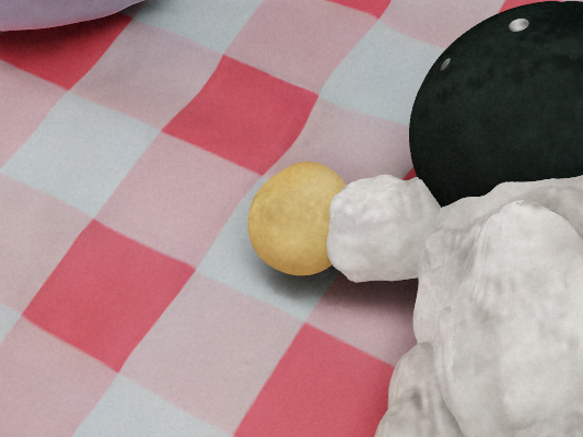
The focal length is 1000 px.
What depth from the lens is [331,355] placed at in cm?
30.2

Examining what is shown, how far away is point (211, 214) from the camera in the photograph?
331 millimetres

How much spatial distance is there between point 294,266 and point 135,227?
0.210 feet

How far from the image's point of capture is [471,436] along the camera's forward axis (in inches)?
9.62

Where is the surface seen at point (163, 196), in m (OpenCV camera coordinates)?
(-0.043, -0.008, 0.337)

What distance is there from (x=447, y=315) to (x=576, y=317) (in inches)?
1.35

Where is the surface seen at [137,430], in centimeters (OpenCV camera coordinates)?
(-4.5, 6.2, 29.3)

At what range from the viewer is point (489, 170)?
26.4 cm

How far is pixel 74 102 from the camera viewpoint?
36.3cm

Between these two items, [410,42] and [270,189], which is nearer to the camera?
[270,189]

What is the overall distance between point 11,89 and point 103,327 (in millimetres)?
108

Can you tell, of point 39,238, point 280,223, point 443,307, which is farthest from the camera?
point 39,238

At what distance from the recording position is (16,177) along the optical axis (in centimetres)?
34.6

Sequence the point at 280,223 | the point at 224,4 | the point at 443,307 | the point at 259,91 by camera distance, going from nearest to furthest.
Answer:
the point at 443,307
the point at 280,223
the point at 259,91
the point at 224,4

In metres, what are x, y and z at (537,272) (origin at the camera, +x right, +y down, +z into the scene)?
(0.059, 0.013, 0.241)

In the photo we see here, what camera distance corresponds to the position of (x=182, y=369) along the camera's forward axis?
0.303 m

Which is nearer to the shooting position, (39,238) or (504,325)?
(504,325)

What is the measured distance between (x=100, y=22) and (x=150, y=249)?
0.105m

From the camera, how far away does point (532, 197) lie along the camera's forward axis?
0.834 ft

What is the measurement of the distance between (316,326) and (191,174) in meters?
0.072

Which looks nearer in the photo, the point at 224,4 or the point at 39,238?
the point at 39,238

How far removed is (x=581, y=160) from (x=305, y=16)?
6.04 inches

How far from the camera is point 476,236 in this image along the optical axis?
26.2cm
